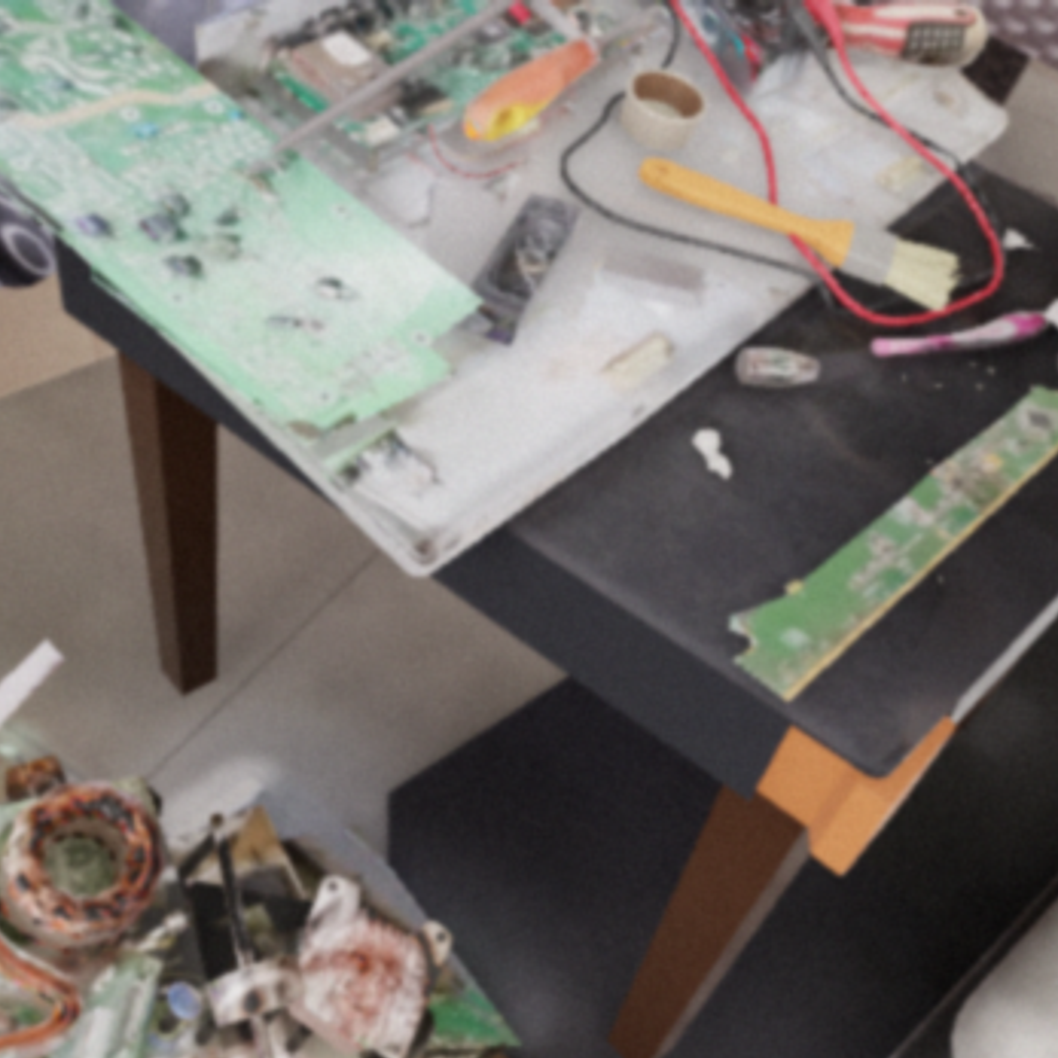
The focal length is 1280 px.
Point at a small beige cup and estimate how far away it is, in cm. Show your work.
Position in the image: (657, 89)
Edges: (625, 91), (698, 128)
Span in the image = √((698 - 625)² + (128 - 91)²) = 82 px
Actual span ≈ 4.5 cm
Distance = focal length · actual span / span in the image = 1280 · 4.5 / 82 = 70.2 cm
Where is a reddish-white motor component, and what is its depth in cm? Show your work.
Position in the image: (385, 974)
Edges: (308, 944), (429, 994)
Span in the image = √((429 - 308)² + (994 - 944)²) = 131 px
Actual span ≈ 7.0 cm
Distance = focal length · actual span / span in the image = 1280 · 7.0 / 131 = 68.4 cm
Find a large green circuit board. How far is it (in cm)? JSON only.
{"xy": [74, 150], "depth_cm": 55.3}
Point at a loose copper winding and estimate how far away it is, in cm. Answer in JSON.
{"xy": [50, 1032], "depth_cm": 58.9}
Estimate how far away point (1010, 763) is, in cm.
101.2
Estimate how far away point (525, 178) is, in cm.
66.5
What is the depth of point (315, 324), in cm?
52.0
